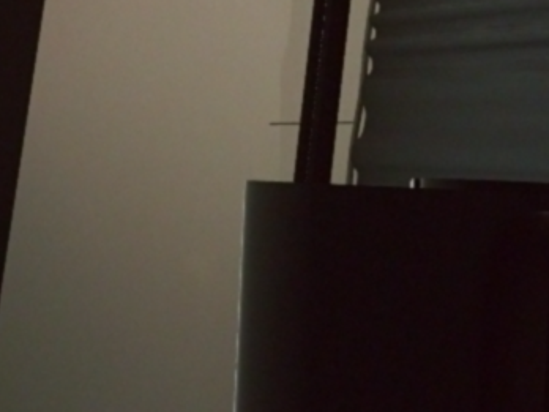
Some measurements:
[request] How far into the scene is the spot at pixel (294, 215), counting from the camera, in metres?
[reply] 0.044 metres
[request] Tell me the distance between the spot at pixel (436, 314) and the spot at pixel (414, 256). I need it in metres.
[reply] 0.003 metres
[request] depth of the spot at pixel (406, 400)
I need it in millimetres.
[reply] 43 millimetres
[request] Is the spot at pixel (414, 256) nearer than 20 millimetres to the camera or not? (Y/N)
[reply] N
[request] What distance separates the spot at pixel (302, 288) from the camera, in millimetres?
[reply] 44 millimetres
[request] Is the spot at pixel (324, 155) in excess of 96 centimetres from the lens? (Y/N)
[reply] Y
